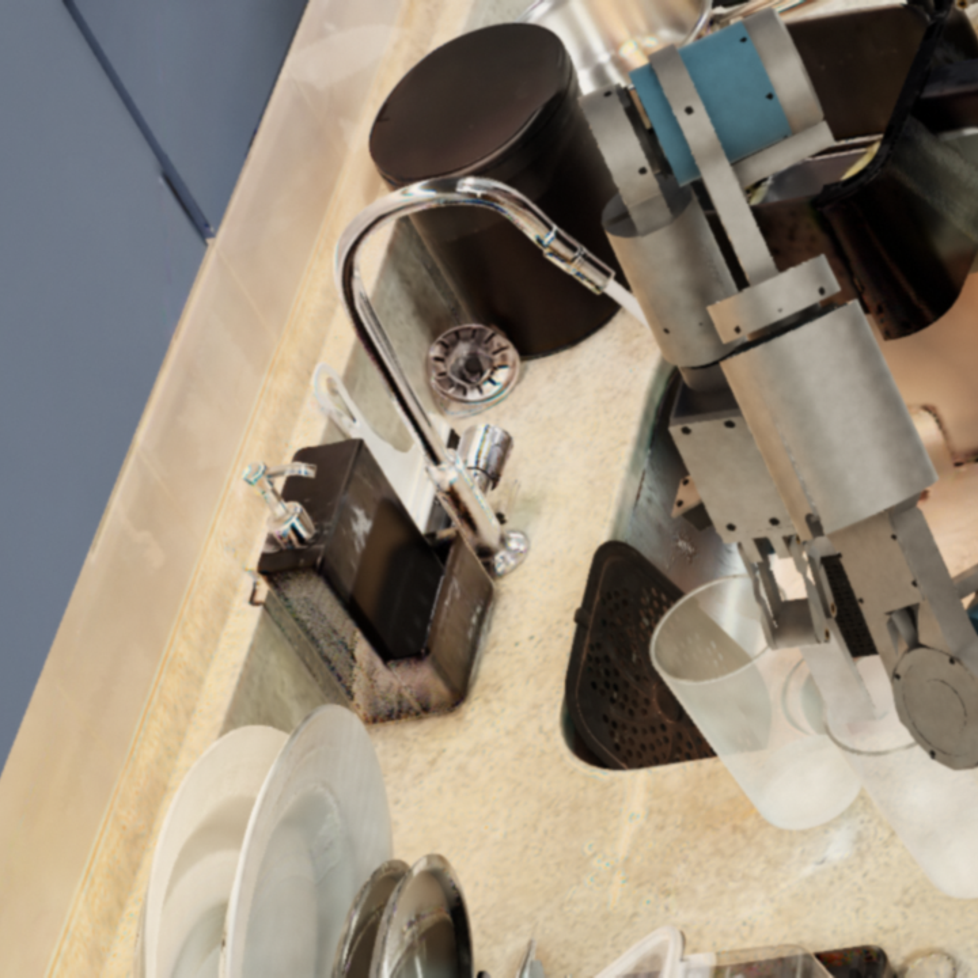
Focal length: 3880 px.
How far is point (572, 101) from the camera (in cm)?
262.1
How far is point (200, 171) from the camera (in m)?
1.818
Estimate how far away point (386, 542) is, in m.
2.454
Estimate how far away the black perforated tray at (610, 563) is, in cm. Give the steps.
True span ≈ 15.0 cm
Edges: (604, 542), (648, 762)
Span in pixels = sqrt((648 - 604)^2 + (762 - 542)^2) = 224 px
Distance = focal length * true span / span in pixels = 3880 * 15.0 / 224 = 259.8 cm
